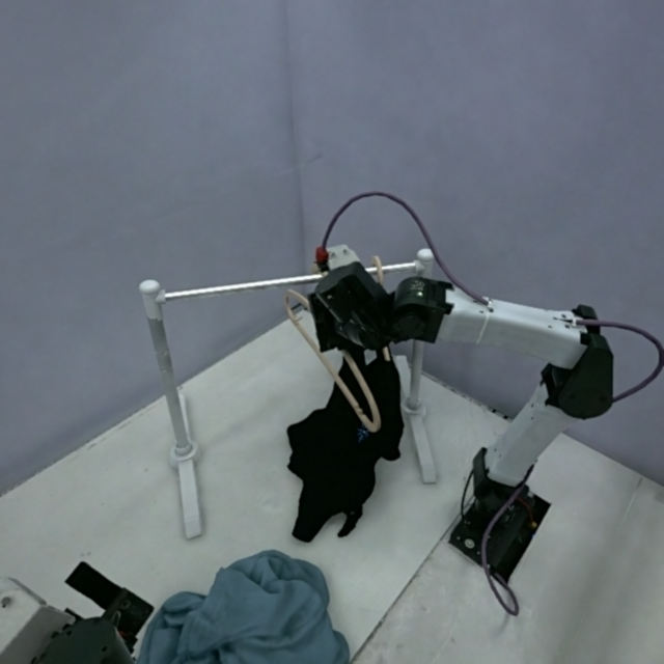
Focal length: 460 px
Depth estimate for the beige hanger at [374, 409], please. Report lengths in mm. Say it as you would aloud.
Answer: Seven hundred forty-six millimetres.
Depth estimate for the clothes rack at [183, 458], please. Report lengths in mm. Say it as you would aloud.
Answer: Nine hundred fifty-six millimetres.
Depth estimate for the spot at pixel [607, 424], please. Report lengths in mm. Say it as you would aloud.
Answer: Nine hundred fifty-four millimetres.
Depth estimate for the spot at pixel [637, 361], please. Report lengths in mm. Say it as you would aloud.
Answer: Eight hundred fifty-one millimetres.
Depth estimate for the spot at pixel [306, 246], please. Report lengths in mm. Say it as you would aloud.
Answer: One thousand three hundred forty-nine millimetres.
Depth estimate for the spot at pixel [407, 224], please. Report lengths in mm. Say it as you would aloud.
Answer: One thousand sixty-three millimetres.
